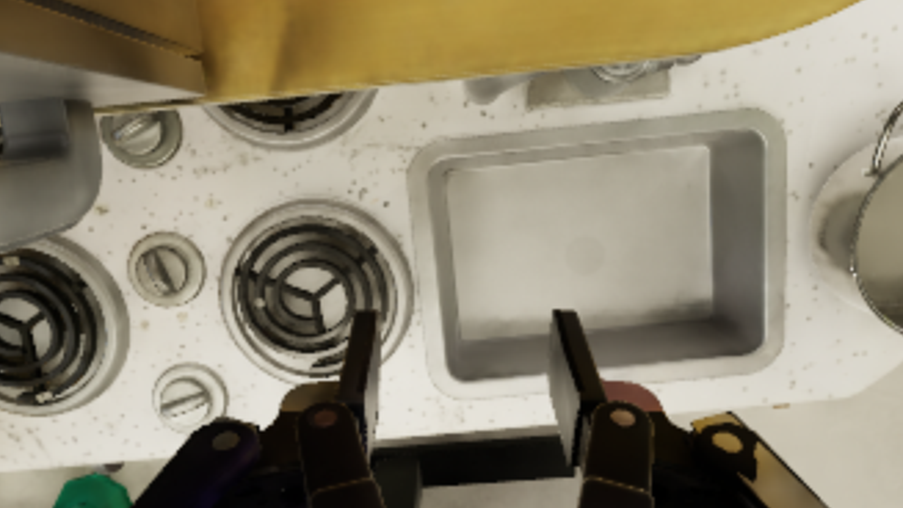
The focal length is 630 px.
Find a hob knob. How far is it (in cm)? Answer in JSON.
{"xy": [158, 263], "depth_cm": 41.8}
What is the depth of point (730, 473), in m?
0.114
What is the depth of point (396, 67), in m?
0.174
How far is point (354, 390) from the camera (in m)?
0.137
